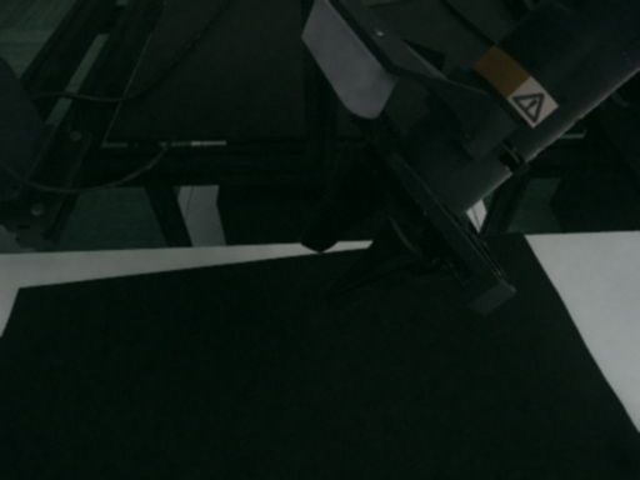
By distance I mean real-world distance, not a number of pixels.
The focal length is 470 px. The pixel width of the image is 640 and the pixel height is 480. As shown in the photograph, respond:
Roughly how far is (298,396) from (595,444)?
0.193 metres

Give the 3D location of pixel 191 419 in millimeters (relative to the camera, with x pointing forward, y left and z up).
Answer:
(308, 84, -118)

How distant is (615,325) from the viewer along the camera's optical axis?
0.355 meters

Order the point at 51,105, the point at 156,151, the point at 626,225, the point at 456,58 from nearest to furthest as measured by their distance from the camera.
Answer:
the point at 156,151
the point at 51,105
the point at 456,58
the point at 626,225

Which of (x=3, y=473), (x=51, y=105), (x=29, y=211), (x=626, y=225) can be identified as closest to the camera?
(x=3, y=473)

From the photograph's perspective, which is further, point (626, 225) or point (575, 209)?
point (575, 209)

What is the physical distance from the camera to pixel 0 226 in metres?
1.074

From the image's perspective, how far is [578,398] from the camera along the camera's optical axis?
0.317 metres

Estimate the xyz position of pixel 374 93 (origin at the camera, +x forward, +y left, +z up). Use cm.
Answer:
(19.9, -2.3, 6.3)

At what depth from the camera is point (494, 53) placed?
23.0 cm

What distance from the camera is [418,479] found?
284mm

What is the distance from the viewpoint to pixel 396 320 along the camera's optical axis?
1.168ft

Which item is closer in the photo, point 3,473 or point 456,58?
point 3,473

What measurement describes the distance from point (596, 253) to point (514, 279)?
0.084 metres

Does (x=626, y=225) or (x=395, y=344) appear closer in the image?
(x=395, y=344)

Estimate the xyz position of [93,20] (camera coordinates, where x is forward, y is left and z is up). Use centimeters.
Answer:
(63.9, 31.0, 30.0)

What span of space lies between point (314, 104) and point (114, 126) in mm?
229

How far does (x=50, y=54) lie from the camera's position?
0.557 meters

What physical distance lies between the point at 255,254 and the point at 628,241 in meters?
0.325

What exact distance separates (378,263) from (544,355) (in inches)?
6.85

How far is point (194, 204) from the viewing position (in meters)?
1.004

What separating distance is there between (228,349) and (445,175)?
20.1 centimetres

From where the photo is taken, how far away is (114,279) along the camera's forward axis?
1.251 ft
